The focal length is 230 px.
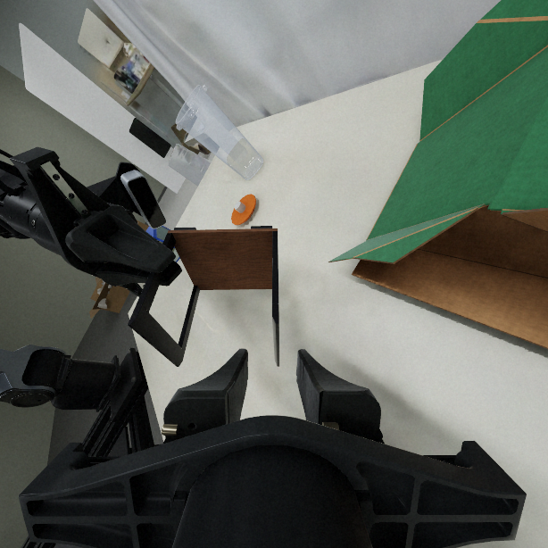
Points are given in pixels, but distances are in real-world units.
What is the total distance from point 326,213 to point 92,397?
0.61 meters

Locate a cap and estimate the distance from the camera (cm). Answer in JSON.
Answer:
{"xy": [244, 212], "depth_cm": 46.7}

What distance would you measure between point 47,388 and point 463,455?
0.60 m

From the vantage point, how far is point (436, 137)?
233 mm

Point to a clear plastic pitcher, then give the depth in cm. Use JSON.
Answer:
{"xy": [191, 120], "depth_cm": 40.5}

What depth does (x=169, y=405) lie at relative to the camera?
9.0 centimetres

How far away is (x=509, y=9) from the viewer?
0.17 meters

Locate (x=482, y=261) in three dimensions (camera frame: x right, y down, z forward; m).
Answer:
(0.175, -0.010, 0.192)

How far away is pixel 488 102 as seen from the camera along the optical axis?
7.14 inches

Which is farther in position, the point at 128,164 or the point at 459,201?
the point at 128,164

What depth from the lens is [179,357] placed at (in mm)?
228

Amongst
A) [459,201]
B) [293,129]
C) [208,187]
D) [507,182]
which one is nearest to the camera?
[507,182]

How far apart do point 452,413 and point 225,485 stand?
0.19 metres

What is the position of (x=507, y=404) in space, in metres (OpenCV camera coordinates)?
(0.161, 0.090, 0.157)

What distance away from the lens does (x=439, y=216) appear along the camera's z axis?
16.6 cm

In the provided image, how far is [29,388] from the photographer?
39.4cm

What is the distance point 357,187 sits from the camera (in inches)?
12.30

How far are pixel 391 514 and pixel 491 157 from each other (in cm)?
19.9

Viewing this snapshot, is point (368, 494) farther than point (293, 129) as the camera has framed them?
No

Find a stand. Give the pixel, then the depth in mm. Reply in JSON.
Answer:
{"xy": [215, 253], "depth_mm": 239}
